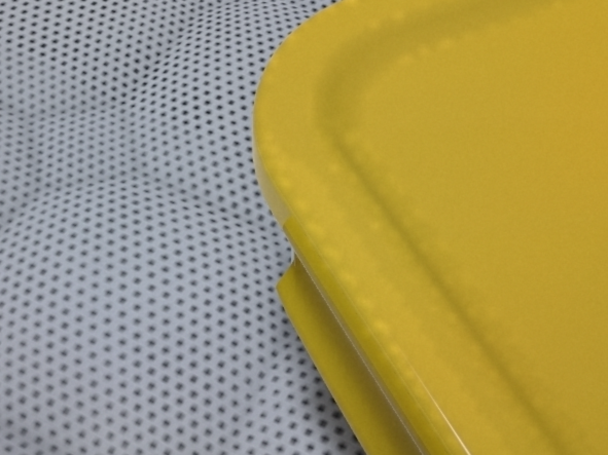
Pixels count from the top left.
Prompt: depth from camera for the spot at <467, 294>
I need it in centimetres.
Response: roughly 13.5 centimetres

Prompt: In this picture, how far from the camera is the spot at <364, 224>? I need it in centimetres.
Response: roughly 13.9 centimetres

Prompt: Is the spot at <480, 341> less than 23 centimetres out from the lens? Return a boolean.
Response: true

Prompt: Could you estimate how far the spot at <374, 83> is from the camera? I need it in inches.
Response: roughly 6.3 inches

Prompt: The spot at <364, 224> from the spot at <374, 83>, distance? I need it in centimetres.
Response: roughly 3.2 centimetres

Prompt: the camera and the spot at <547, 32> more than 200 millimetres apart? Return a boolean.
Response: false

